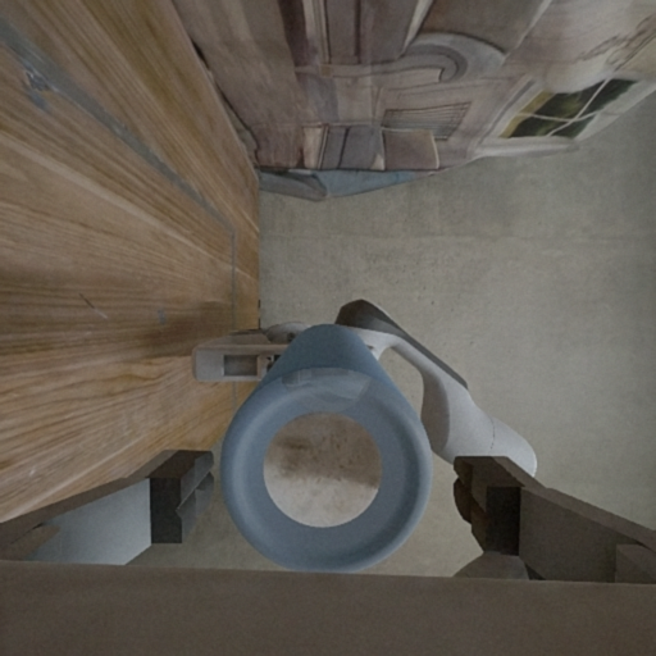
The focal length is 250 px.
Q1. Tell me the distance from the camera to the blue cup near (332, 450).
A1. 8.1 centimetres

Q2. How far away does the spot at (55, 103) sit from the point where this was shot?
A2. 22.0 centimetres

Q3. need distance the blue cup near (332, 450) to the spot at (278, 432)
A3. 1.8 centimetres

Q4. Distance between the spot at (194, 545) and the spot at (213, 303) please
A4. 90.0 centimetres

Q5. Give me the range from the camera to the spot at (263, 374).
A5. 21.9 centimetres

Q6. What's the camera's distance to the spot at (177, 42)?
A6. 39.2 centimetres

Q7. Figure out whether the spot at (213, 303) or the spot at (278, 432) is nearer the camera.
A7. The spot at (278, 432)

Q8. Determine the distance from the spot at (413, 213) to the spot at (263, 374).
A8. 84.6 centimetres

